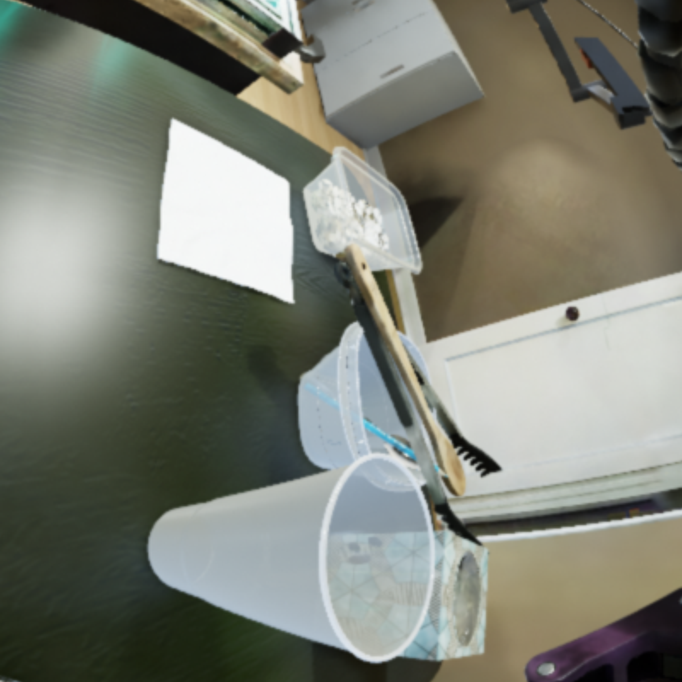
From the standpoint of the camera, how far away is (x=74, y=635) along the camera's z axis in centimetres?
18.6

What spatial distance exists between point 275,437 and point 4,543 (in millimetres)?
249

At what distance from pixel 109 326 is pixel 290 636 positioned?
0.980 ft

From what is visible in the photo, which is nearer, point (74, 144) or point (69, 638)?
point (69, 638)

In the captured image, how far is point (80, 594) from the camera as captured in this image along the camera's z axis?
0.663 ft

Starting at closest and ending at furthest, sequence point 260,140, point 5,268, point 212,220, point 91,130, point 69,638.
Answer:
point 69,638
point 5,268
point 91,130
point 212,220
point 260,140

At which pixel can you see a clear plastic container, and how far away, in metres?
(331, 213), 0.507 metres

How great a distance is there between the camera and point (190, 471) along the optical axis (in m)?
0.302

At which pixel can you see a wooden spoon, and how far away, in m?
[375,302], 0.372 m

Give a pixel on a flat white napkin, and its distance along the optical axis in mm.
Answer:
(239, 196), 439 mm

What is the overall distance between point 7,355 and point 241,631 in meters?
0.265

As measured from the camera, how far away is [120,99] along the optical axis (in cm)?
33.7

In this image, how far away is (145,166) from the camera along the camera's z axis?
34.7 centimetres

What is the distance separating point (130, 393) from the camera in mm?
282

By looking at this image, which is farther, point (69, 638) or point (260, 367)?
point (260, 367)

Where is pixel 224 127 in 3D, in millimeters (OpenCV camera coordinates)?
(-131, -249, 453)

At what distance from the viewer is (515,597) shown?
0.722m

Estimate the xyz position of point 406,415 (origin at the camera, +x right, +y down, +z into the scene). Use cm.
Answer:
(6.0, 6.7, 39.3)

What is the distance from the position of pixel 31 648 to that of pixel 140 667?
79 millimetres

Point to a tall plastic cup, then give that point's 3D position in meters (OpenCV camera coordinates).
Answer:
(275, 551), at (-0.028, 0.086, 0.165)

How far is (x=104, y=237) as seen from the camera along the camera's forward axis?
0.297 metres
